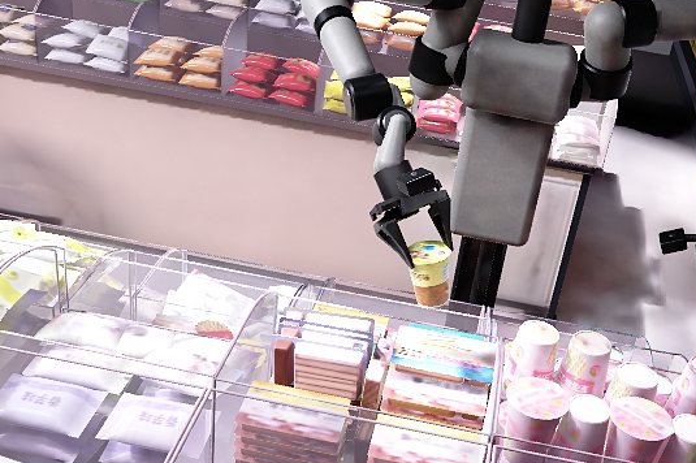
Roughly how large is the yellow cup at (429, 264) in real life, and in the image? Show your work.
True size ≈ 9.9 cm
Opposite edges: (429, 240), (429, 308)
Size in the image = 308 - 240 = 68 px
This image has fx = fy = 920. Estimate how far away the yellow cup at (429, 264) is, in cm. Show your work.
Depth = focal length * true size / size in the image = 920 * 9.9 / 68 = 133.9 cm
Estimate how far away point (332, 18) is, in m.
1.402
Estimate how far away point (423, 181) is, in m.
1.232
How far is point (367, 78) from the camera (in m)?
1.327
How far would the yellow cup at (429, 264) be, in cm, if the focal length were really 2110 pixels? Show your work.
Depth = focal length * true size / size in the image = 2110 * 9.9 / 68 = 307.2 cm
